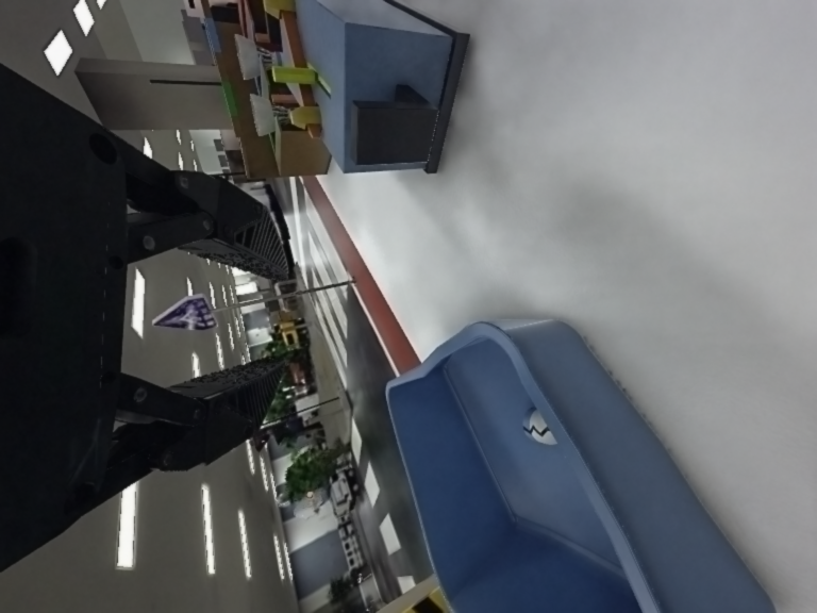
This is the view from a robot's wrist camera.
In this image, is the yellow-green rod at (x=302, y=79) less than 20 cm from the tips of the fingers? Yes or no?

No

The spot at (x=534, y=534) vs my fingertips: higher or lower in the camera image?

Lower

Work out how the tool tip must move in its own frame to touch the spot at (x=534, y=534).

Right by 19.9 cm, down by 21.6 cm, forward by 13.8 cm

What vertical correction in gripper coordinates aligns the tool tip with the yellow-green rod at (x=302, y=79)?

Up by 22.2 cm

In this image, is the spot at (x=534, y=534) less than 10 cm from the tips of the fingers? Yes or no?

No

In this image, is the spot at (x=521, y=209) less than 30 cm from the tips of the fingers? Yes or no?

Yes

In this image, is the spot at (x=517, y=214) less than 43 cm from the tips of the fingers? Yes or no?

Yes

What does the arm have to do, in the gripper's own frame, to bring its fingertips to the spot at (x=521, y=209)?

Right by 16.7 cm, up by 8.7 cm, forward by 5.7 cm

